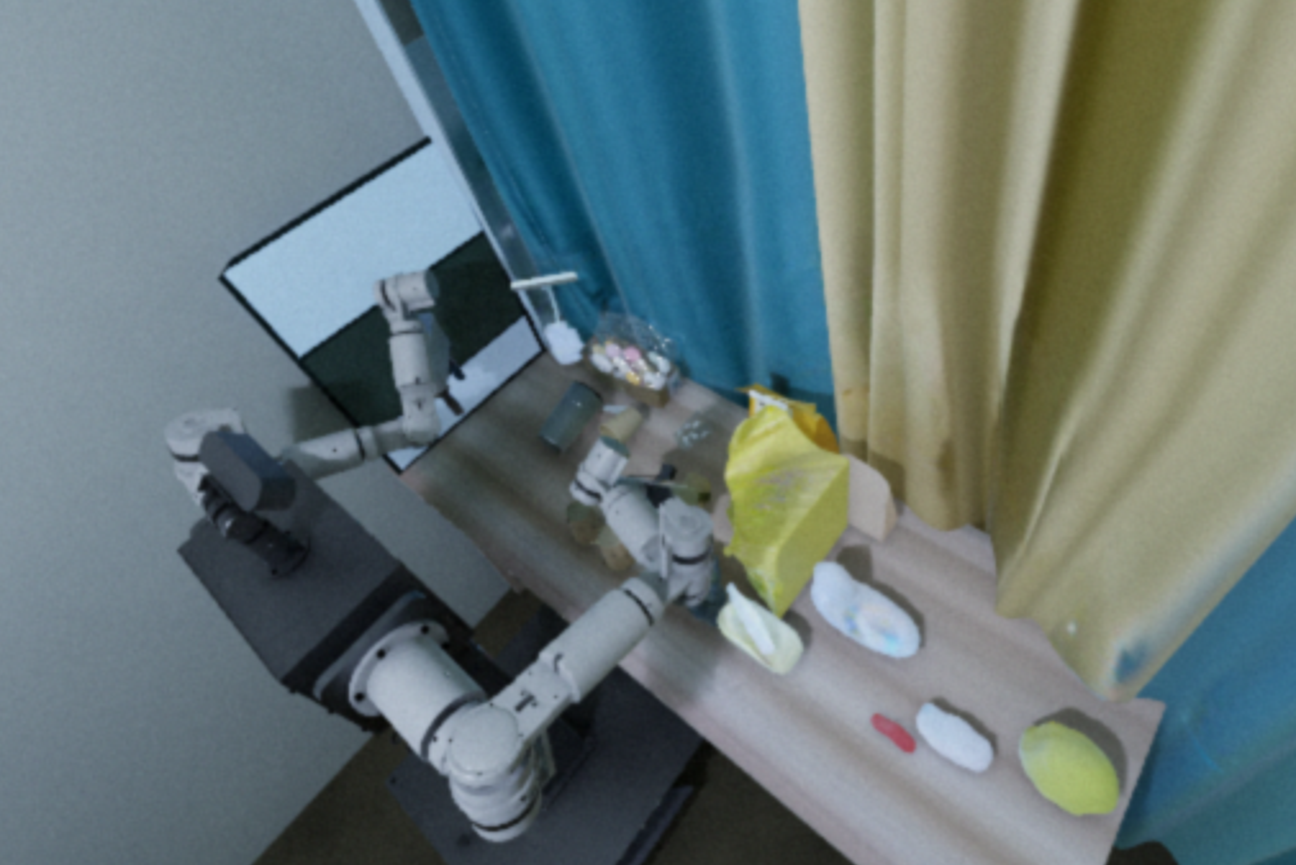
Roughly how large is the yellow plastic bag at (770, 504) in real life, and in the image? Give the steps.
True size ~ 26.1 cm
Endpoints: (734, 556), (815, 444)
Apparent size = sqrt((815 - 734)**2 + (556 - 444)**2) = 138 px
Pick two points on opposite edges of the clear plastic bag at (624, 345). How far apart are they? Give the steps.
True size ~ 21.4 cm
Endpoints: (593, 335), (674, 363)
Apparent size = sqrt((674 - 593)**2 + (363 - 335)**2) = 86 px
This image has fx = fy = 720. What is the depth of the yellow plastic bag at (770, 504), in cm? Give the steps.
Distance = focal length * true size / apparent size = 720 * 26.1 / 138 = 136.2 cm
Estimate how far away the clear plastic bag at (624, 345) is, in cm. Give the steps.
Distance = focal length * true size / apparent size = 720 * 21.4 / 86 = 179.2 cm
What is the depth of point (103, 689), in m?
1.422
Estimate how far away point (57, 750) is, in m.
1.398
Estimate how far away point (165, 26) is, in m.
1.115
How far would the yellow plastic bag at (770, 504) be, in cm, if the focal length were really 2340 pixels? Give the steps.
Distance = focal length * true size / apparent size = 2340 * 26.1 / 138 = 442.6 cm
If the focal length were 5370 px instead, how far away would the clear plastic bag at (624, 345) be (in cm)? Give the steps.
Distance = focal length * true size / apparent size = 5370 * 21.4 / 86 = 1336.3 cm
